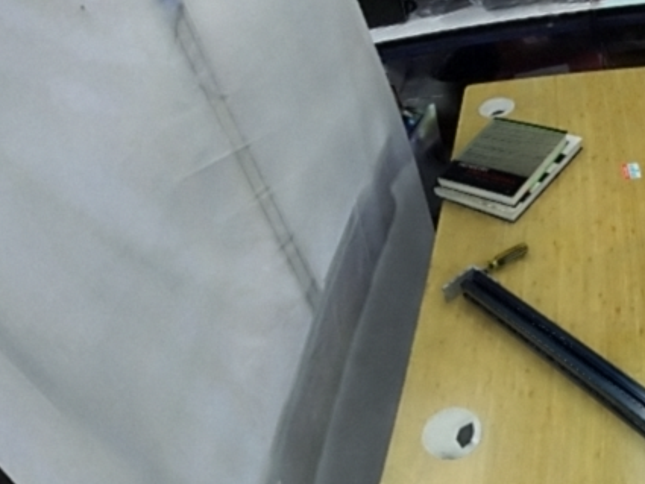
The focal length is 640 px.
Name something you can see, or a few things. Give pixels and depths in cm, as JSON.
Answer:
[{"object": "book", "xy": [574, 149], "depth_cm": 132.0}]

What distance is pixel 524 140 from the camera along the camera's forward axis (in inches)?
52.23

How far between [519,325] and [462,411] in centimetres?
16.8

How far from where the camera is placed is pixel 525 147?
4.282ft

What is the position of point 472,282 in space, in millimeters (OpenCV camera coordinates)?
(264, 71, 1096)

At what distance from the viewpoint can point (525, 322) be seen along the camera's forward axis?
98.7 centimetres

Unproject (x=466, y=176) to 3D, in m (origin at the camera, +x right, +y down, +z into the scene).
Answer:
(0.300, -0.137, 1.301)

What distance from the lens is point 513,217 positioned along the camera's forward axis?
4.048ft

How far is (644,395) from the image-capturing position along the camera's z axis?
80.8 cm

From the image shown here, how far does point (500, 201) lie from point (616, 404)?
1.738 feet

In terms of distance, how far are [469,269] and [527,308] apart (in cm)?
15.5

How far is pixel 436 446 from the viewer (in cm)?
92.6

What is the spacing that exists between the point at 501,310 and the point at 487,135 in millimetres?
511

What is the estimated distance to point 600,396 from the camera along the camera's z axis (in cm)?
86.5

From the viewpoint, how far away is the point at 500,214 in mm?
1255
